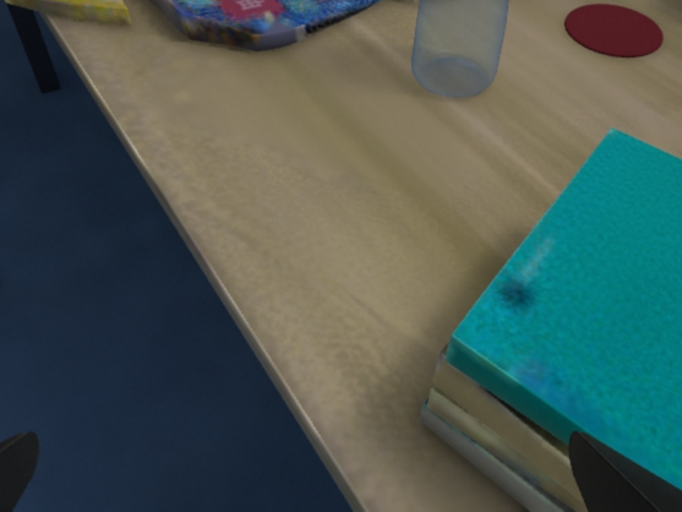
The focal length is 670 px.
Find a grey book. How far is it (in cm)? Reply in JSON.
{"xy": [522, 489], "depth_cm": 33.3}
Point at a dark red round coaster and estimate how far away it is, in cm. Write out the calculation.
Position in the image: (622, 37)
Edge pixels: (565, 18), (662, 42)
Size in pixels = √((662 - 565)² + (42 - 18)²) = 100 px
Real size ≈ 9.1 cm
Depth = focal length × real size / size in pixels = 670 × 9.1 / 100 = 61.0 cm
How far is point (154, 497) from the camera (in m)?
1.059
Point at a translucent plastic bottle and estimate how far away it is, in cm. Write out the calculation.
Position in the image: (469, 60)
Edge pixels: (415, 31), (501, 43)
Size in pixels = √((501 - 415)² + (43 - 31)²) = 87 px
Real size ≈ 7.0 cm
Depth = focal length × real size / size in pixels = 670 × 7.0 / 87 = 53.9 cm
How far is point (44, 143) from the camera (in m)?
1.602
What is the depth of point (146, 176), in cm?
51.2
